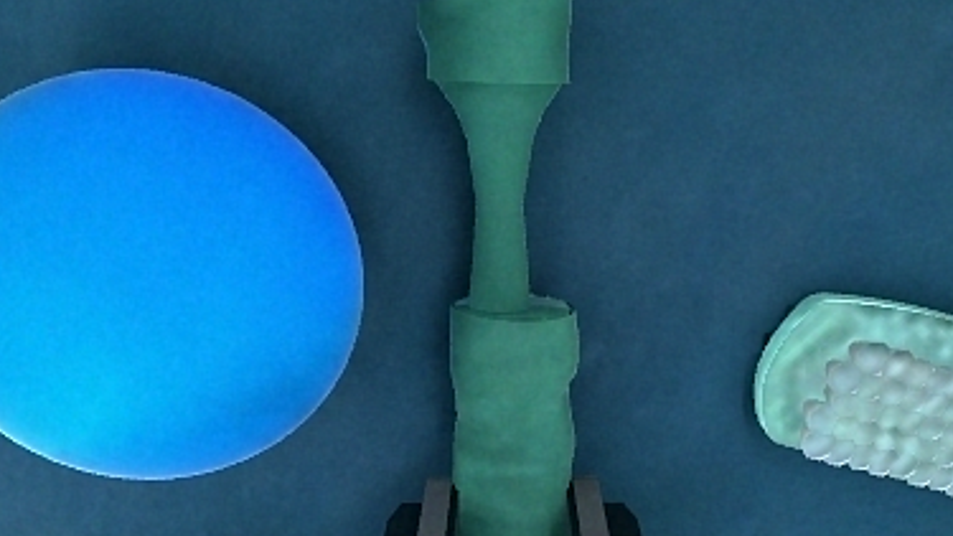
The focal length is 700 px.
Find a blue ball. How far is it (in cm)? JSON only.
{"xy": [194, 268], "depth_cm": 8.4}
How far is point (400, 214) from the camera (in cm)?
13.5
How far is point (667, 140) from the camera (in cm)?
12.9
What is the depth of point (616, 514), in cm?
13.5
